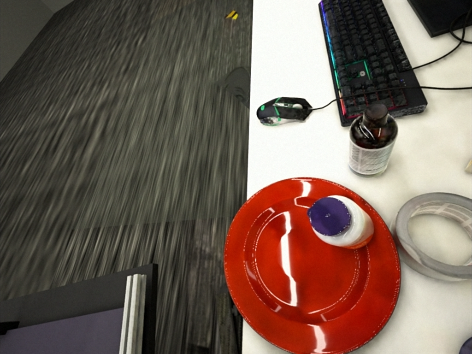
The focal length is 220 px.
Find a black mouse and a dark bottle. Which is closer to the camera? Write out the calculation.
Black mouse: at (290, 109), depth ≈ 47.9 cm
Dark bottle: at (374, 160), depth ≈ 32.3 cm
Depths: 32.3 < 47.9
Closer to the camera: dark bottle
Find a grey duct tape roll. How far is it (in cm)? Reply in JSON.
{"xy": [436, 200], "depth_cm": 28.4}
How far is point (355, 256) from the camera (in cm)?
33.0
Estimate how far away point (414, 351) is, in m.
0.266
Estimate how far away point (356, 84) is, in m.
0.432
